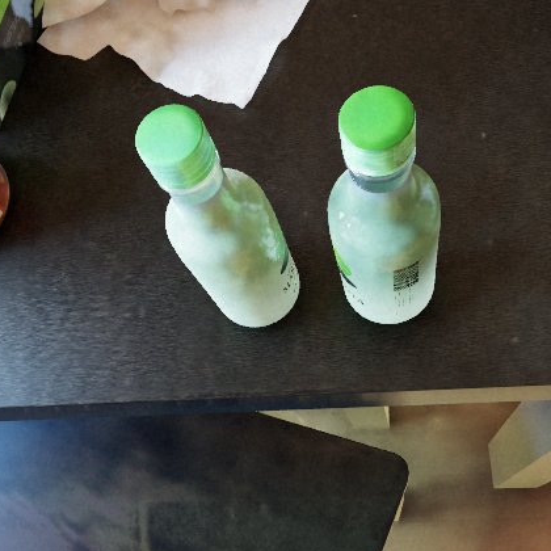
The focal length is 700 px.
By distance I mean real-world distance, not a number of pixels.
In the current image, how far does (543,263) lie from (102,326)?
247 mm

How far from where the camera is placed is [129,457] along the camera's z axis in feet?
2.17

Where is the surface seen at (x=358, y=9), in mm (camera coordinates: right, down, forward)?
(53, -171, 453)

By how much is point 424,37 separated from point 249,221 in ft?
0.70

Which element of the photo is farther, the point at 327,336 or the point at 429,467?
the point at 429,467

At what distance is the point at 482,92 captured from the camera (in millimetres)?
415

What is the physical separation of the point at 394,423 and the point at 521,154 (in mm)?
744

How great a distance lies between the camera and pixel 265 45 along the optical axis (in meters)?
0.45

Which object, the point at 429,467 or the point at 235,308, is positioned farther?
the point at 429,467

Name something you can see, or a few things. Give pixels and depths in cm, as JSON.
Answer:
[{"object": "bottle", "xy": [217, 227], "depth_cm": 28.9}]

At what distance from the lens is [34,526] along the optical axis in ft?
2.15

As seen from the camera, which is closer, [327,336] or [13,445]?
[327,336]

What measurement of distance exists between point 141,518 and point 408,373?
37.9 cm

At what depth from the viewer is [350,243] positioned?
28.8 centimetres

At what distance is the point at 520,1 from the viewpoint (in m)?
0.43

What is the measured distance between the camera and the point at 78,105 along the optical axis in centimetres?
46.6

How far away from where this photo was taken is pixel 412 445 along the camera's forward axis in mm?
1062

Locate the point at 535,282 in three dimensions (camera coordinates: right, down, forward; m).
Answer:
(0.136, 0.004, 0.369)
